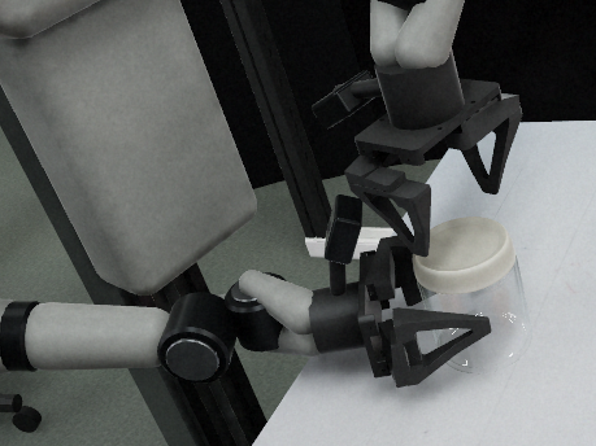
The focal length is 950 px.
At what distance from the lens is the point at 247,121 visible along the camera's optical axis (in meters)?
2.575

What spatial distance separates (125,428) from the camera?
1958 mm

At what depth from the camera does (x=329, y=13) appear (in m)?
2.349

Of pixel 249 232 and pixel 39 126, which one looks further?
pixel 249 232

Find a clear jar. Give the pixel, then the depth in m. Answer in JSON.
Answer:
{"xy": [504, 332], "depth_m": 0.765}

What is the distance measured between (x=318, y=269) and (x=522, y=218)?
1290mm

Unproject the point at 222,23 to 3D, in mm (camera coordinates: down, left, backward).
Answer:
(-509, 192, -2437)

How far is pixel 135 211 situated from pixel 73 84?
134 mm

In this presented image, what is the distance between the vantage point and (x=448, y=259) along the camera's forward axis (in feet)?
2.482

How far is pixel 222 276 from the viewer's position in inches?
92.18

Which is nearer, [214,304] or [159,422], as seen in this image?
[214,304]

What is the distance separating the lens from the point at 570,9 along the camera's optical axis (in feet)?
6.800

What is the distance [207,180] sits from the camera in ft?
3.072

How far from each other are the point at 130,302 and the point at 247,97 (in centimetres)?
154.0

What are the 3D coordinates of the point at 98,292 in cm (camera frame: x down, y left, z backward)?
(8.0, 23.1, -110.4)

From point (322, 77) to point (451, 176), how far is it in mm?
1406

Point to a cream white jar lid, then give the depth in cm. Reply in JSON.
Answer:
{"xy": [456, 246], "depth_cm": 76.9}

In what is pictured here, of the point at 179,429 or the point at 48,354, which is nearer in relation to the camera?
the point at 48,354

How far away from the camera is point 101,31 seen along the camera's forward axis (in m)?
0.830
